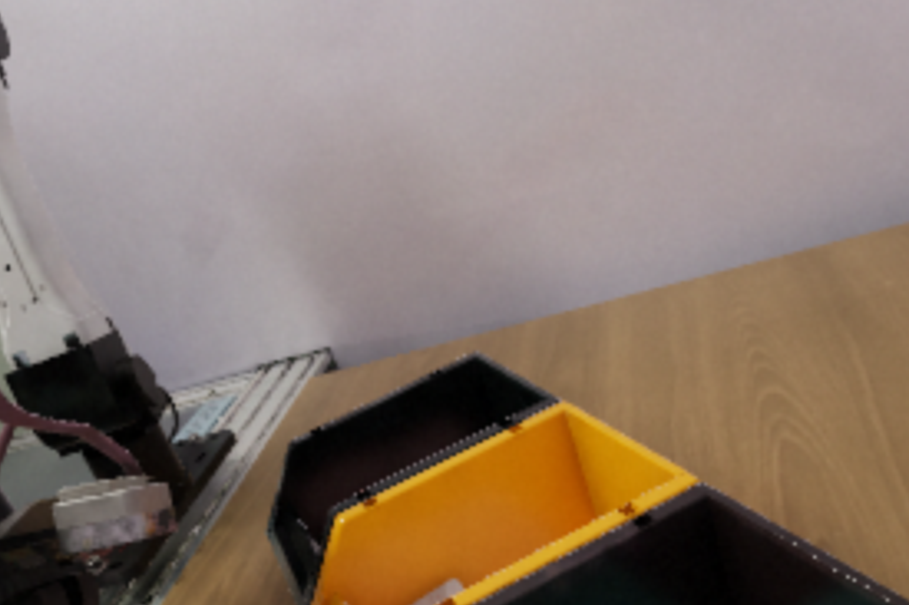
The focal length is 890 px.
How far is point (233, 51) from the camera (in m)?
0.857
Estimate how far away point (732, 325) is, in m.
0.677
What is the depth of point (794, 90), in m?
0.759
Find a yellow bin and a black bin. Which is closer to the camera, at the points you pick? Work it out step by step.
Yellow bin: pixel (517, 504), depth ≈ 48.6 cm
Black bin: pixel (355, 467), depth ≈ 58.6 cm
Compare the depths: 48.6 < 58.6
Closer to the camera: yellow bin
